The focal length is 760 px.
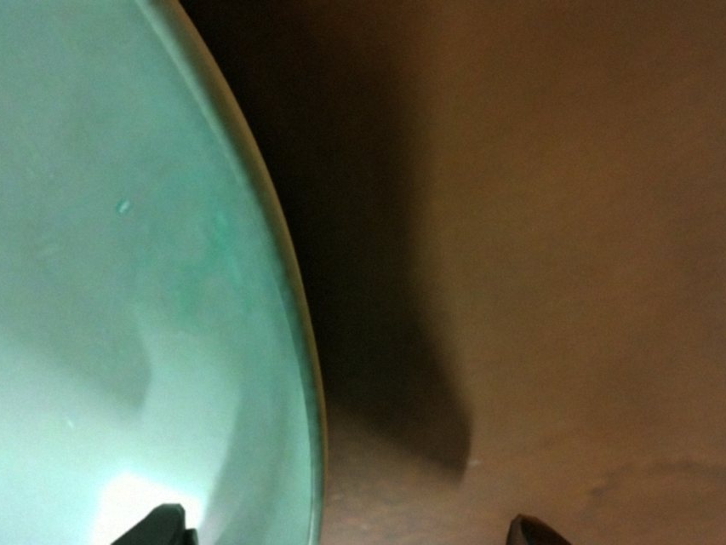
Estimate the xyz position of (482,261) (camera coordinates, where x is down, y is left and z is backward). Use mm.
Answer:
(-1, -15, -95)

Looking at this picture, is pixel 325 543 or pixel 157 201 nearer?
pixel 157 201

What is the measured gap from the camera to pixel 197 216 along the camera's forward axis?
9.8cm

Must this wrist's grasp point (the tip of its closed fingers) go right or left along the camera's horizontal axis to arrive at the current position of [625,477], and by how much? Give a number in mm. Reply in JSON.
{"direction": "right", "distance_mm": 38}

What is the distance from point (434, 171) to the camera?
9.2 centimetres

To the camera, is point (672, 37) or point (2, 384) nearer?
point (672, 37)

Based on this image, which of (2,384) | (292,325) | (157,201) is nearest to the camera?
(292,325)

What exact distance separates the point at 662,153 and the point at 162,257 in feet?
0.210

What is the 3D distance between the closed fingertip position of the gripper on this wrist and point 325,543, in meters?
0.030

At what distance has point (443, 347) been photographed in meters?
0.102

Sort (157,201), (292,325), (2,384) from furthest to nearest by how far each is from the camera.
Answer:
(2,384)
(157,201)
(292,325)

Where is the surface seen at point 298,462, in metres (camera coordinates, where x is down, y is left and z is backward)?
(0.026, 0.009, -0.104)

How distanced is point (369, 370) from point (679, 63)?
0.055 m

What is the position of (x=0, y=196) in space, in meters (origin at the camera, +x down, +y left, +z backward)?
(-0.011, 0.051, -0.105)

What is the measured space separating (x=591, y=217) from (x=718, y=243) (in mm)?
14

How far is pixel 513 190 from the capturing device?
0.296 feet

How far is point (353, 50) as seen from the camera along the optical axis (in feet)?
0.287

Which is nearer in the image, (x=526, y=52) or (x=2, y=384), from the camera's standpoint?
(x=526, y=52)

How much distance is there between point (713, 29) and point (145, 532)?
0.080 m

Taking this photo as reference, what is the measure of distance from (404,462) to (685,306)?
46 mm

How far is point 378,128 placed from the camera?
0.091 m

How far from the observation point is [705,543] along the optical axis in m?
0.106

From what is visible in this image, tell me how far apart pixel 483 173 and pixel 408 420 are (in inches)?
1.54

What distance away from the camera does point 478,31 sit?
83 mm

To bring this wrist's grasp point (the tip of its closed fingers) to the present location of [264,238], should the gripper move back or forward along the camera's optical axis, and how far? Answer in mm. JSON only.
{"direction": "back", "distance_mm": 24}

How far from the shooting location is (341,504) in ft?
0.395

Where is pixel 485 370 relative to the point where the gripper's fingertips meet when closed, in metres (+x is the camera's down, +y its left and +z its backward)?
(-0.023, -0.019, -0.005)
